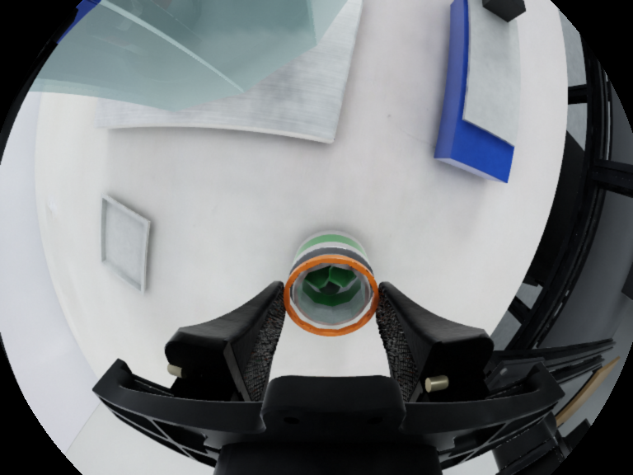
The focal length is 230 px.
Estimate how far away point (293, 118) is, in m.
0.115
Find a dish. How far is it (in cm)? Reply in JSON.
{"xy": [116, 237], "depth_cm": 16.7}
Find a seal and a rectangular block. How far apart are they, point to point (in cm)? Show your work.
Seal: at (314, 331), depth ≈ 12.7 cm
Rectangular block: at (476, 140), depth ≈ 10.8 cm
Gap in the image plane ≈ 15.1 cm
Depth gap = 12.7 - 10.8 = 1.9 cm
Total distance = √(gap in the image plane² + depth gap²) = √(15.1² + 1.9²) = 15.2 cm
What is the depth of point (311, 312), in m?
0.134
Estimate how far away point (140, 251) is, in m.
0.169
